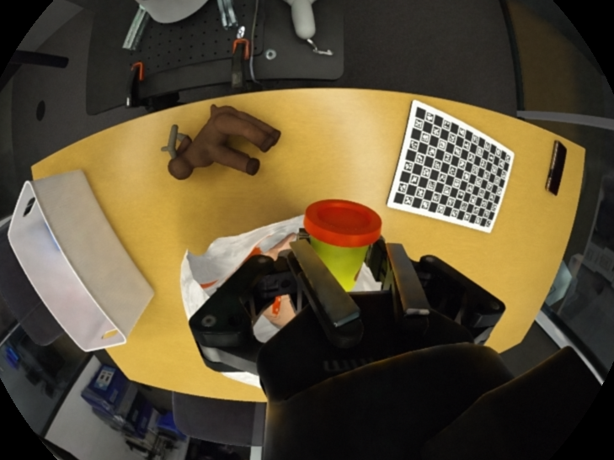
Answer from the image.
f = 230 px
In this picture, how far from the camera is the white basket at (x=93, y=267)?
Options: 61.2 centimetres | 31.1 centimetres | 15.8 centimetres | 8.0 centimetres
31.1 centimetres
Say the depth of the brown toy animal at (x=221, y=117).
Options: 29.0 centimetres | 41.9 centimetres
29.0 centimetres
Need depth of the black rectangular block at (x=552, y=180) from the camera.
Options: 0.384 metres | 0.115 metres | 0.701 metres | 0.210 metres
0.384 metres
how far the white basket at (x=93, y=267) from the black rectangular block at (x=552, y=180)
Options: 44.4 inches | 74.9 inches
44.4 inches
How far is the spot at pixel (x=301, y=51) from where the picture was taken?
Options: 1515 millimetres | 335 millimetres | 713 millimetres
335 millimetres
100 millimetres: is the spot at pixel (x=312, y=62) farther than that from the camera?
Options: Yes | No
Yes
